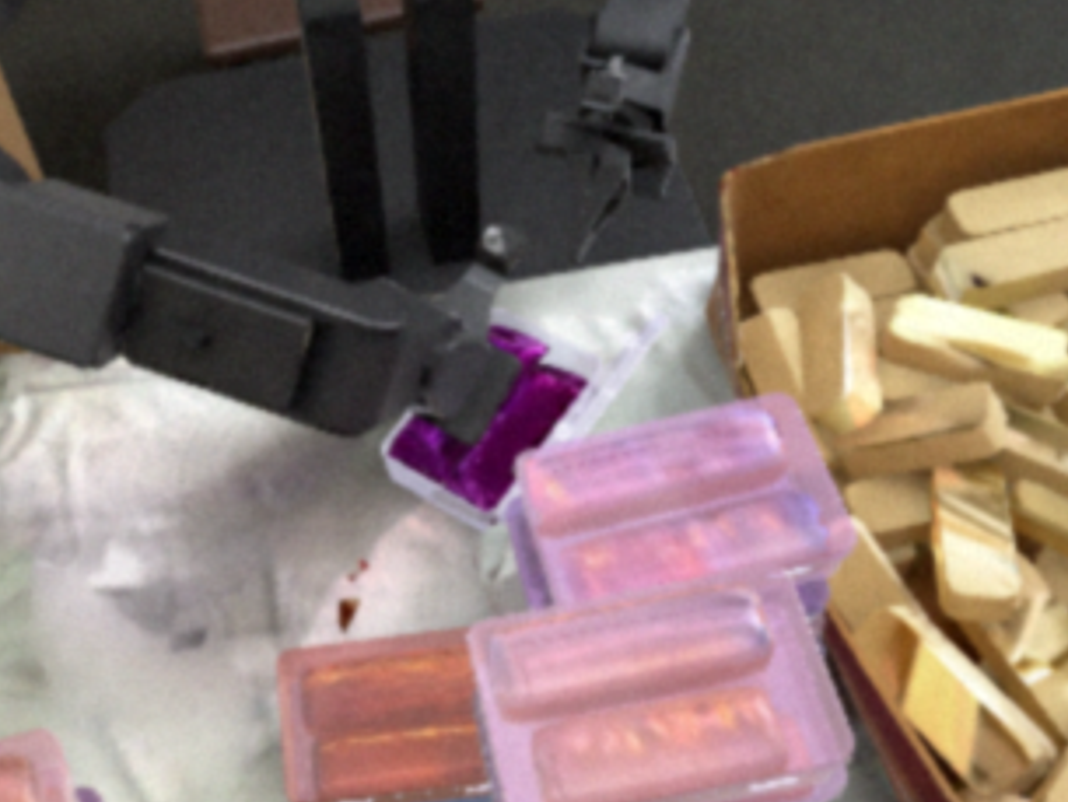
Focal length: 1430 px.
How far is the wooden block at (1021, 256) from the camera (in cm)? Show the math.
Real size ≈ 4.8 cm
Opposite edges: (1015, 231), (1032, 300)
Size in the image = √((1032 - 1015)² + (300 - 231)²) = 71 px
Distance = focal length · real size / size in the image = 1430 · 4.8 / 71 = 96.7 cm
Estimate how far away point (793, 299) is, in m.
1.038
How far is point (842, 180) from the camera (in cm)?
100.0
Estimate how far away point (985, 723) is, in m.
0.814
